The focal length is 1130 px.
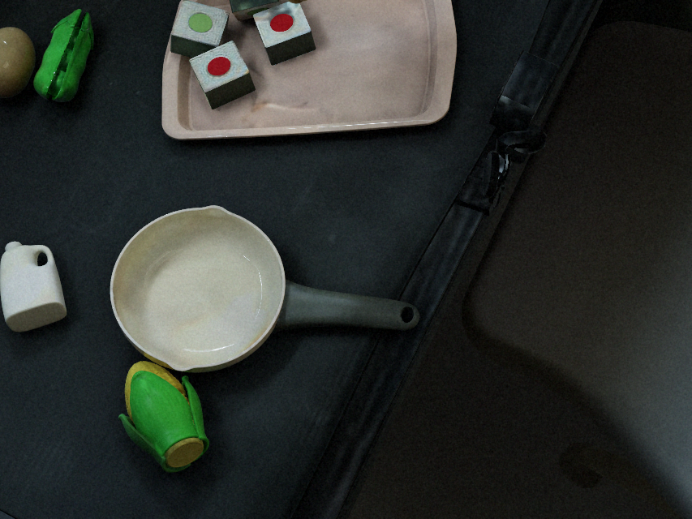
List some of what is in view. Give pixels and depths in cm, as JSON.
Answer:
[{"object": "pan", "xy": [195, 289], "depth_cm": 78.1}, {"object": "toy food cube", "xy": [204, 27], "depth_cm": 87.4}, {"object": "small white container", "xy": [35, 288], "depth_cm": 78.1}]

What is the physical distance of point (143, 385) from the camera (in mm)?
715

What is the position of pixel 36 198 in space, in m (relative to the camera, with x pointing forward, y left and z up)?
(0.855, 0.234, 0.046)

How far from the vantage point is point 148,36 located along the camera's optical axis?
0.918 m

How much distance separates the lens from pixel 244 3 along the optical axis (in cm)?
87.0

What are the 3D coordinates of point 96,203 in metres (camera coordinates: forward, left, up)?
(0.844, 0.186, 0.041)

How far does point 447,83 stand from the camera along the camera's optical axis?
0.832 m

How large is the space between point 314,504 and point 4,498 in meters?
0.206

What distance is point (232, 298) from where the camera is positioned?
78.0 centimetres

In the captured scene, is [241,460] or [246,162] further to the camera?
[246,162]

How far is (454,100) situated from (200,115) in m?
0.193

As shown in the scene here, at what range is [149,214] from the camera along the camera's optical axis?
2.727 feet

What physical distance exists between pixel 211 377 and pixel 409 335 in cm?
13.5

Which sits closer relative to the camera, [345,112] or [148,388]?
[148,388]

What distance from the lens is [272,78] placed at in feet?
2.864

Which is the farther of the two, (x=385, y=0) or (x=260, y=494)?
(x=385, y=0)

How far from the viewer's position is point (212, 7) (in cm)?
88.5

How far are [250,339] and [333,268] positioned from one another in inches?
3.01
